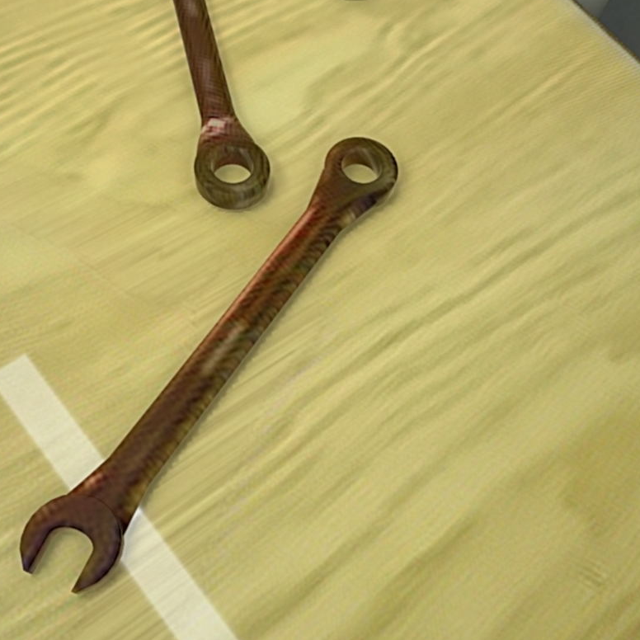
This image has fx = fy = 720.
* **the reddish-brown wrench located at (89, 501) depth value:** 0.21 m.
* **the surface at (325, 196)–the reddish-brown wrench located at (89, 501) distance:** 0.13 m.
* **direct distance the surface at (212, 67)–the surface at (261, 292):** 0.10 m.
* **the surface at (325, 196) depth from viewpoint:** 0.26 m.
